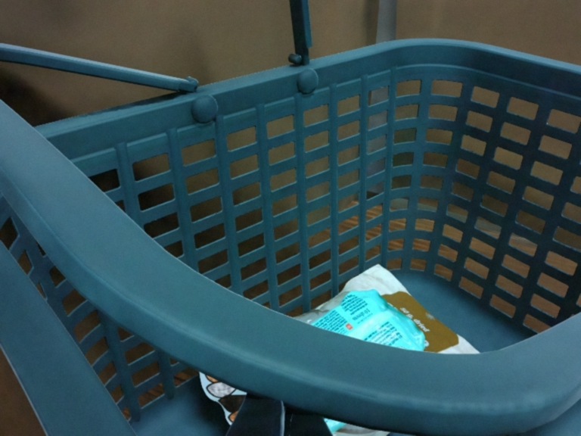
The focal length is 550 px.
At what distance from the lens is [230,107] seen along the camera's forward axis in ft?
1.250

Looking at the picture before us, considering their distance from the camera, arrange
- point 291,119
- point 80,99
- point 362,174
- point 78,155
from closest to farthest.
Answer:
point 78,155 → point 80,99 → point 362,174 → point 291,119

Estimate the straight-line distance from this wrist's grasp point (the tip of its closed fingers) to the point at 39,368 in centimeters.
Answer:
10.0

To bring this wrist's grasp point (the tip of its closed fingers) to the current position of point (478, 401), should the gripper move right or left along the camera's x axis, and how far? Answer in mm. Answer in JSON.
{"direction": "right", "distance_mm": 33}

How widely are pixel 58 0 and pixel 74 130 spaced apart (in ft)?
0.245

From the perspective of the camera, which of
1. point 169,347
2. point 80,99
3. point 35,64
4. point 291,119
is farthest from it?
point 291,119

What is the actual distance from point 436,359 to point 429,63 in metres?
0.433

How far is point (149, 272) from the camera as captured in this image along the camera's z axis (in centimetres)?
9.7

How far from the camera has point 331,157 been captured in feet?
1.517

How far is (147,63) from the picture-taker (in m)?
0.386

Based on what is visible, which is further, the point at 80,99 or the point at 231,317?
the point at 80,99

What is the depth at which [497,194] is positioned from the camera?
19.27 inches

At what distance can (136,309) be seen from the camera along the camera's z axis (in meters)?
0.088

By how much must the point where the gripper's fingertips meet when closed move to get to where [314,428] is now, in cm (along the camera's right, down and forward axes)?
(0.5, -0.4, -1.6)

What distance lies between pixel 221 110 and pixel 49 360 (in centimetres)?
24.2

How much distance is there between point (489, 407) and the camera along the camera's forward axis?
0.294 ft

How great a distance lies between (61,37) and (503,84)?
0.339m

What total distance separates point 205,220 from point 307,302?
0.152 m

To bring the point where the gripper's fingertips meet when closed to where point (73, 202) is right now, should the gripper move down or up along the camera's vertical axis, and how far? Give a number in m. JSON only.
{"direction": "up", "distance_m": 0.037}

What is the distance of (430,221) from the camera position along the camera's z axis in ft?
2.432

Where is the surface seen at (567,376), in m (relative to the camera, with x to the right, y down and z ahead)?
(0.054, 0.031, 0.108)

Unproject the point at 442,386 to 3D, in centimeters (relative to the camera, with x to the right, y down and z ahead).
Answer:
(2.5, 2.8, 9.1)

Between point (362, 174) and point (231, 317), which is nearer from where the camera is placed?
point (231, 317)

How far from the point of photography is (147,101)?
13.91 inches

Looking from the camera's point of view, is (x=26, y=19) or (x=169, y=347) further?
(x=26, y=19)

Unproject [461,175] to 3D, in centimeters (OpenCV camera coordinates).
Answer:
(15.8, -3.9, 51.3)

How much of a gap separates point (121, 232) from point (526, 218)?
0.671 m
